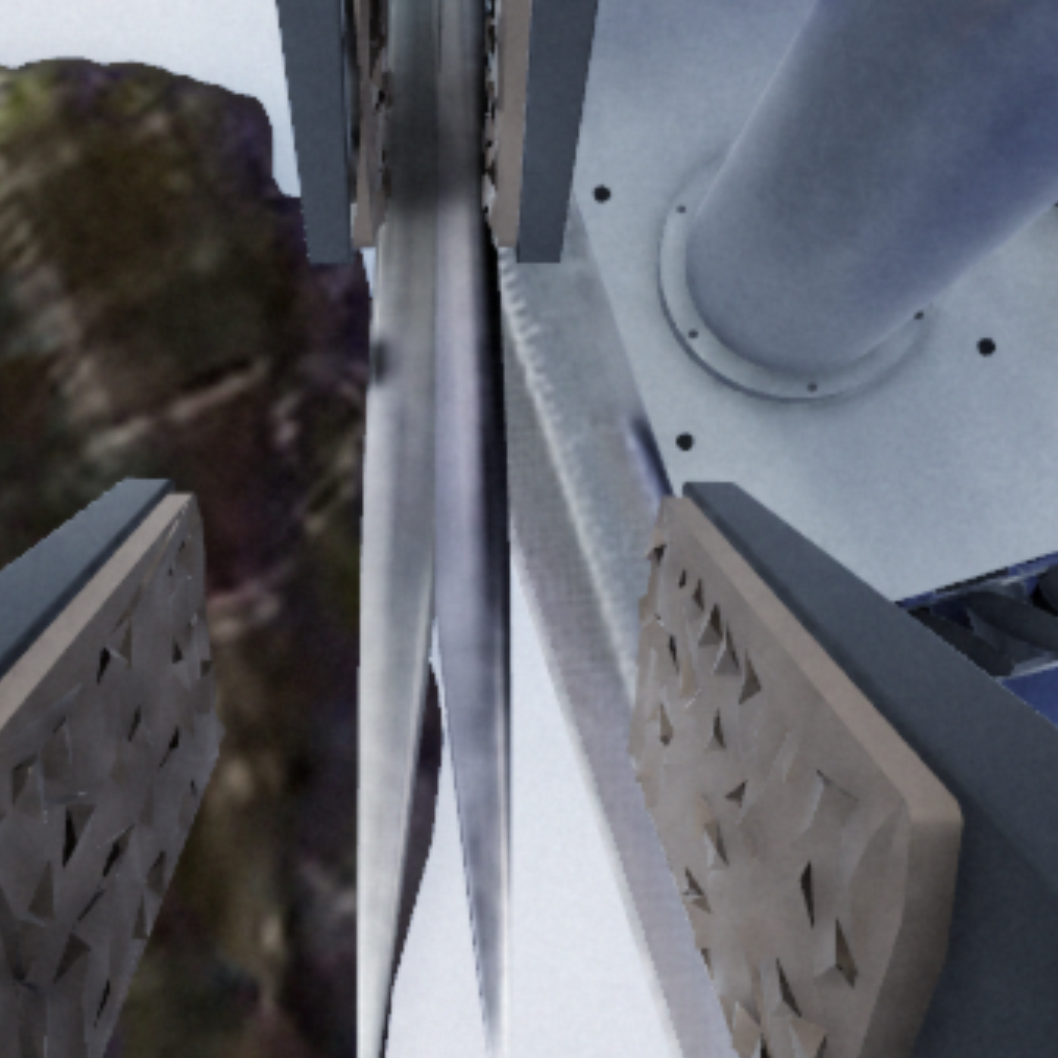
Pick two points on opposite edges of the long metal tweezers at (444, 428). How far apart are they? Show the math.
Physical size ≈ 1.5 cm
Edges: (367, 428), (506, 428)
Size in the image = 506 - 367 = 139 px
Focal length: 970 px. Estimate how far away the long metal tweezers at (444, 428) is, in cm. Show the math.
Depth = focal length × physical size / size in the image = 970 × 1.5 / 139 = 10.5 cm
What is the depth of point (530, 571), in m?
0.202
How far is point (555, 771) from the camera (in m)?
0.200
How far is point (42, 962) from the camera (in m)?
0.047
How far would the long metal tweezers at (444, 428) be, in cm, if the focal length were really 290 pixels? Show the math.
Depth = focal length × physical size / size in the image = 290 × 1.5 / 139 = 3.1 cm
